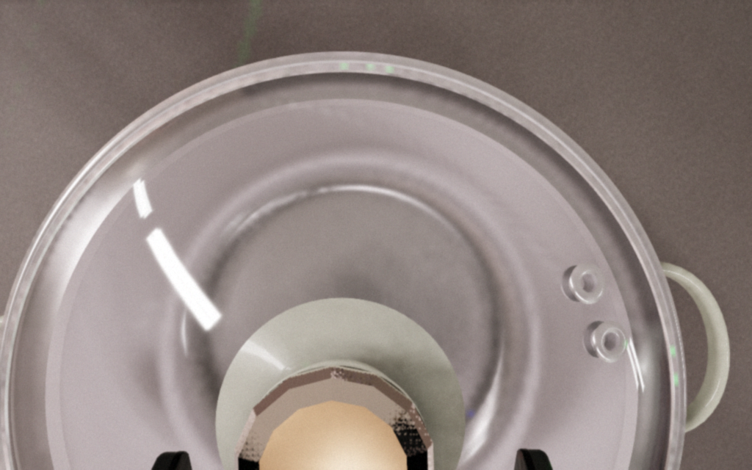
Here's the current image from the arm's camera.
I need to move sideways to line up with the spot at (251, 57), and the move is 0.073 m left.
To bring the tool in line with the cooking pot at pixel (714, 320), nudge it right.
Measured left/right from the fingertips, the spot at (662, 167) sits 0.190 m right.
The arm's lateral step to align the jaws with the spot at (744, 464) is 0.241 m right.
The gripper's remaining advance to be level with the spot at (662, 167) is 0.208 m.
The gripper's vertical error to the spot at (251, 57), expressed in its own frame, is 0.075 m up.
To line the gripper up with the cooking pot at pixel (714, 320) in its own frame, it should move 0.142 m right and 0.010 m down.
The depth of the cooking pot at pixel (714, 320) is 0.197 m.
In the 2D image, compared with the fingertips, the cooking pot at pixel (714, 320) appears higher.
